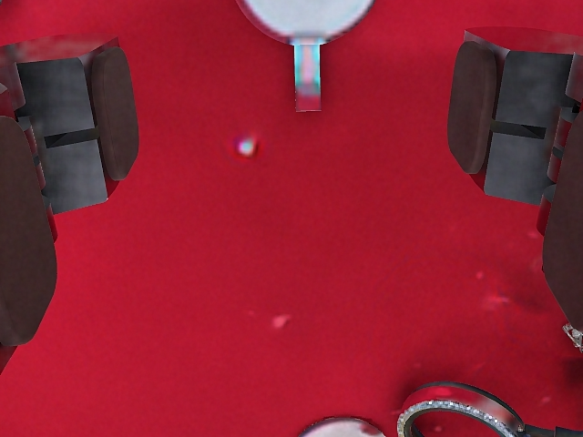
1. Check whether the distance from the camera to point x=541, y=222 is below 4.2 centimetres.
No
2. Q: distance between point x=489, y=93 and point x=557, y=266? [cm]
Somewhere around 4.9 centimetres.
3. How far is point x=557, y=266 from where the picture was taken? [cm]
Maybe 7.9 centimetres.
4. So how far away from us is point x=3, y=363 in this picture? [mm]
I'd estimate 69 millimetres.
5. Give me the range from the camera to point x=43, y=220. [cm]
I'd say 8.0 centimetres.
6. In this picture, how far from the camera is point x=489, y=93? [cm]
That's 11.3 centimetres.
